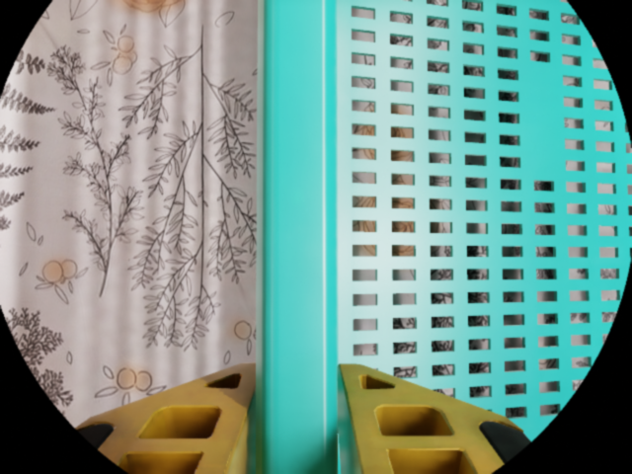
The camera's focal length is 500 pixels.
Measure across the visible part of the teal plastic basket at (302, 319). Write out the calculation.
Real span: about 15.5 cm
Edge pixels: (443, 6), (443, 389)
Apparent span = 389 - 6 = 383 px
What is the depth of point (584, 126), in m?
0.22
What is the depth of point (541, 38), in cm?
24.1
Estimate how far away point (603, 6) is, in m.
0.01
